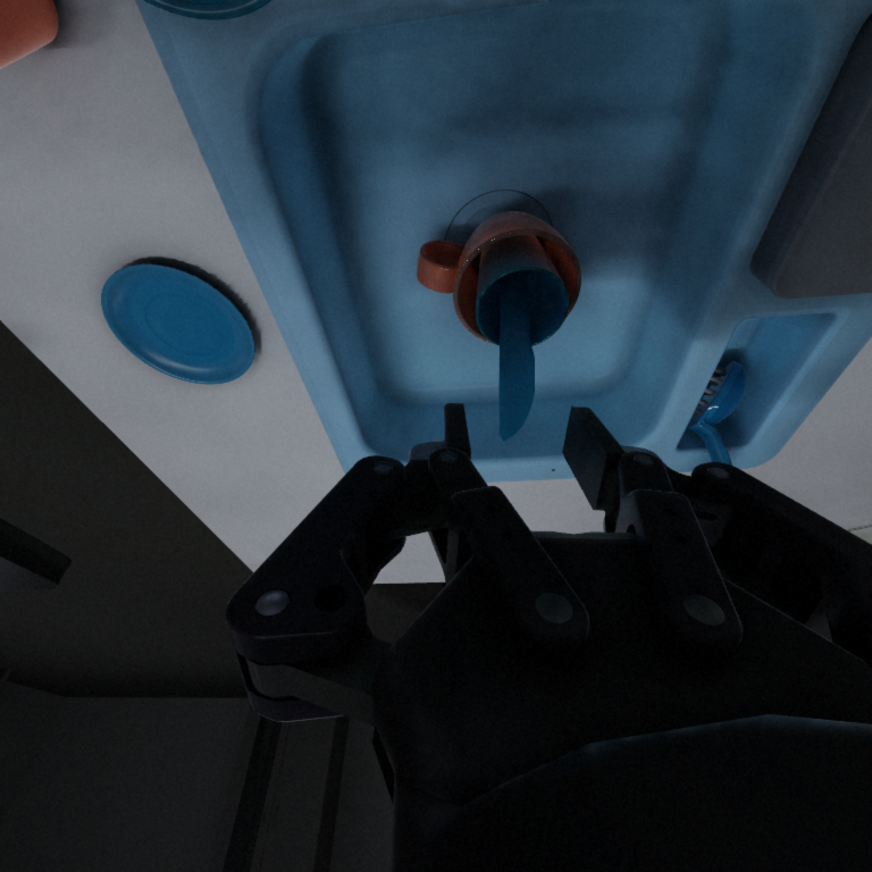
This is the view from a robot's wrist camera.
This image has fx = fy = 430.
[request] vertical gripper-frame offset to point (516, 203)?
[reply] up: 76mm
[request] you're the gripper. is the blue plate @ (190, 330) less than 120mm from your fingertips? (yes/no)
[reply] no
[request] Is point (728, 178) less than 300mm away from the gripper tips or not? (yes/no)
[reply] yes
[request] Which way is the blue utensil @ (521, 385) from the fingertips, left or right, and how far?
[reply] right: 9mm
[request] How big is the gap between the gripper tips and point (112, 144)?
[reply] 258mm
[request] Relative to my fingertips, how far to the side is point (516, 203)?
[reply] right: 10mm
